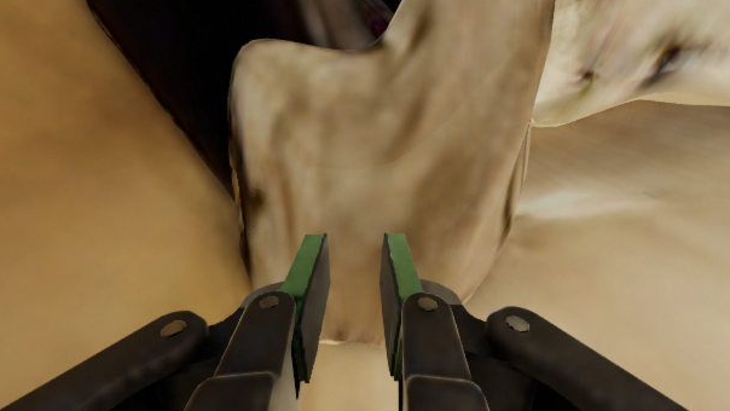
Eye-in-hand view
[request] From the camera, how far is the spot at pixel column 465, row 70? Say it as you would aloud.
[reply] One hundred eleven millimetres
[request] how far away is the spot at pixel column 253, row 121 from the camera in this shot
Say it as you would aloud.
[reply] One hundred sixty-eight millimetres
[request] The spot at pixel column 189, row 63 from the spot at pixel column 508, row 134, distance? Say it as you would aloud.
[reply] Two hundred eighteen millimetres
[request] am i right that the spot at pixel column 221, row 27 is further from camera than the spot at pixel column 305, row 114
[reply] Yes
